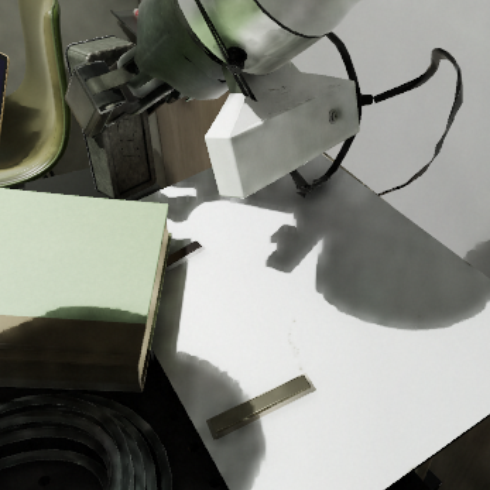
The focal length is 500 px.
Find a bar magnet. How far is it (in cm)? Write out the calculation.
Pixel: (246, 417)
Endpoints: (209, 430), (311, 381)
Span in pixels = √((311 − 209)² + (430 − 381)²) = 113 px
Physical span ≈ 6.1 cm
Distance = focal length × physical span / span in pixels = 500 × 6.1 / 113 = 27.0 cm
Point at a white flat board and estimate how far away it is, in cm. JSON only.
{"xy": [305, 274], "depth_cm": 33.6}
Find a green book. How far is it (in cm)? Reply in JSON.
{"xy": [57, 305], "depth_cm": 28.2}
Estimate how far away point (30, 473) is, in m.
0.271
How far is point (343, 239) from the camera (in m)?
0.354
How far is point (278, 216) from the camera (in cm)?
37.9
